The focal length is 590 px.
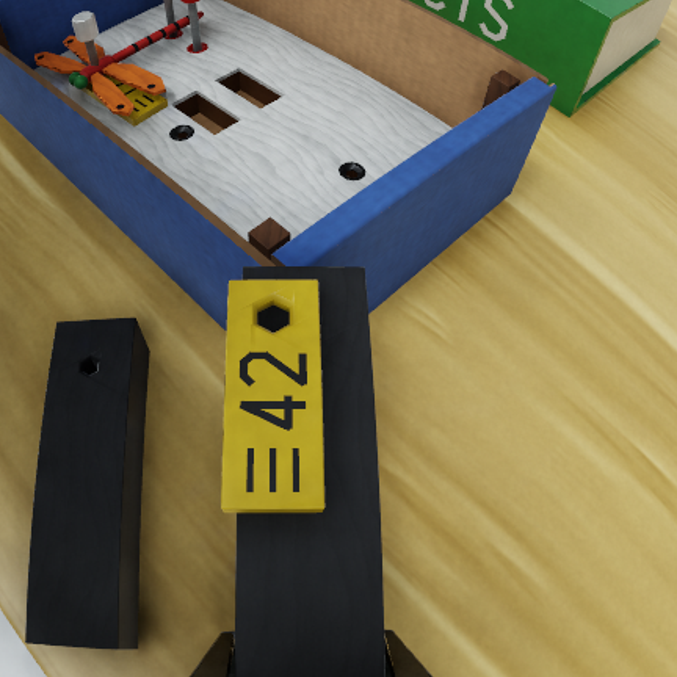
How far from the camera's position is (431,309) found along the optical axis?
207 mm

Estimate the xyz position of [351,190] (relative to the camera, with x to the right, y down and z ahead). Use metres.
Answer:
(0.005, -0.054, 0.210)

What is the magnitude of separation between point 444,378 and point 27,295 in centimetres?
15.3

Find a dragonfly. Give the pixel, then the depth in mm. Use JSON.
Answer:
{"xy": [112, 94], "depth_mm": 218}

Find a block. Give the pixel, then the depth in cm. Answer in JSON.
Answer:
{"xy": [331, 618], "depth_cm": 9.4}

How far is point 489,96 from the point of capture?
200mm

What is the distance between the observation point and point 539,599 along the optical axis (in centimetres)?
16.0

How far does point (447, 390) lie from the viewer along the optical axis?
192 mm

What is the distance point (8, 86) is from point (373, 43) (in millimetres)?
154

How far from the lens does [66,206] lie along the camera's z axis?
0.220 m

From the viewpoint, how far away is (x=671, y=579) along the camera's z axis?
16.6cm

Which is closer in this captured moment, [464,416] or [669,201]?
[464,416]

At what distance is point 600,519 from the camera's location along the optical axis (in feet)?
0.572

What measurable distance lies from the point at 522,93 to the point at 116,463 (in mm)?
171

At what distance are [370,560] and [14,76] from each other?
20.9cm

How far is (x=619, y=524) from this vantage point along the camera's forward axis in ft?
0.571

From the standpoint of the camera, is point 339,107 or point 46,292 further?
point 339,107

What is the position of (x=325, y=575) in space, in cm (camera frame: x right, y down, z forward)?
(-0.2, 4.1, 9.7)

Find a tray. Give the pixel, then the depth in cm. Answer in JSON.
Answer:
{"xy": [450, 193], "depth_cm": 18.0}

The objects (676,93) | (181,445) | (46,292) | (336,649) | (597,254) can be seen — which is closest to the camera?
(336,649)
